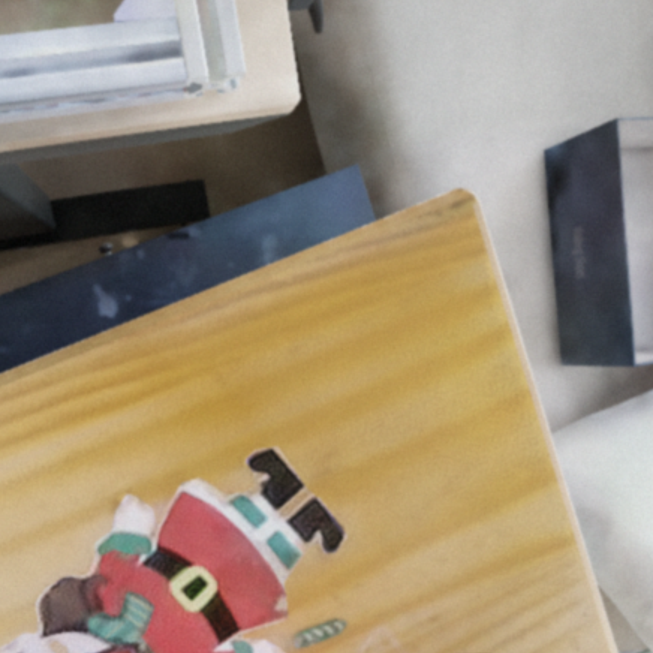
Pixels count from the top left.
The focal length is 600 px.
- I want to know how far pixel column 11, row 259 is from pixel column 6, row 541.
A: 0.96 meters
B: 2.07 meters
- A
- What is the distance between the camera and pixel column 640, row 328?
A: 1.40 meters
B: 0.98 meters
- B
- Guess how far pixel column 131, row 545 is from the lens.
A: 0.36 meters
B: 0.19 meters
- B
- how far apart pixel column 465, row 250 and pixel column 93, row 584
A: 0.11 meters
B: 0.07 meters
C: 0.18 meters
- C
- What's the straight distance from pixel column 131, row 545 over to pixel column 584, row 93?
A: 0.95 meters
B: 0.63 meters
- A
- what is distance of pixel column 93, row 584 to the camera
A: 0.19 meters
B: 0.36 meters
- A
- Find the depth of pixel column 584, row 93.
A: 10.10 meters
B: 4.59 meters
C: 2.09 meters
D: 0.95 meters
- D
